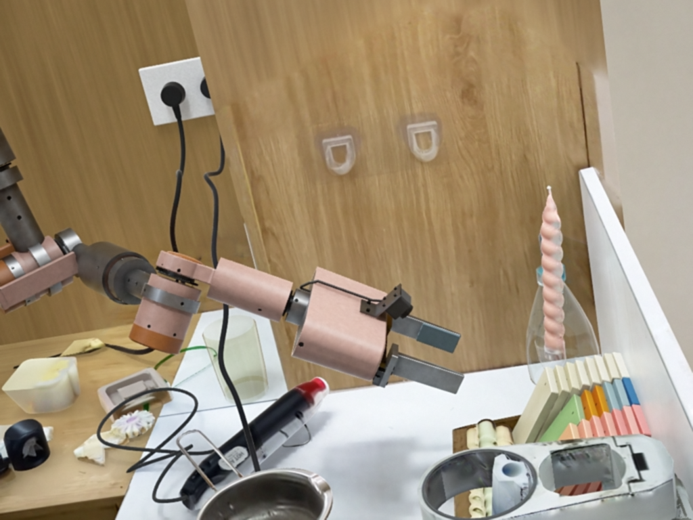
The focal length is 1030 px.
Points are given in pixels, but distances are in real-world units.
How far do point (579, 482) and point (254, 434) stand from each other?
513 millimetres

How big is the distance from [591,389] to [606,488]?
0.907ft

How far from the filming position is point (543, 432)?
1052 mm

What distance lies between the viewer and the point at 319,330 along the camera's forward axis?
994mm

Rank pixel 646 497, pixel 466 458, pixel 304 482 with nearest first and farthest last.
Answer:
pixel 646 497 < pixel 466 458 < pixel 304 482

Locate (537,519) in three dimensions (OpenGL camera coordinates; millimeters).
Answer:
(130, -177, -703)

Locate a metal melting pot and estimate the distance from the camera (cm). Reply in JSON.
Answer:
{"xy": [246, 491], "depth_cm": 96.2}

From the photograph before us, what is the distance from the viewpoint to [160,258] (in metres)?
1.038

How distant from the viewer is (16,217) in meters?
1.270

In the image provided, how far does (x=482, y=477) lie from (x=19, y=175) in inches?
29.74

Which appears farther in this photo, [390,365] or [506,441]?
[506,441]

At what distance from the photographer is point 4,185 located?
1254mm

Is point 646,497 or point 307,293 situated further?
point 307,293

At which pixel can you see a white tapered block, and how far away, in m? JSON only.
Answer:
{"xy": [44, 382], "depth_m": 1.430}

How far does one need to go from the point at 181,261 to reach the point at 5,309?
1.083ft

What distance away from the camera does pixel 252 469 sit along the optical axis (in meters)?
1.189

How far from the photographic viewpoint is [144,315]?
1.027m

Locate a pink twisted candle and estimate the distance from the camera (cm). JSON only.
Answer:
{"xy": [549, 248], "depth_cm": 108.6}

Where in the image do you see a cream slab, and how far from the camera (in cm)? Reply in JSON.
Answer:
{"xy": [537, 412], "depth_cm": 105.1}

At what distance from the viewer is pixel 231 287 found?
103.4 cm

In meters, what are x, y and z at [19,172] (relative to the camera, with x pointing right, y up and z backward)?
(-0.405, 0.108, -1.278)
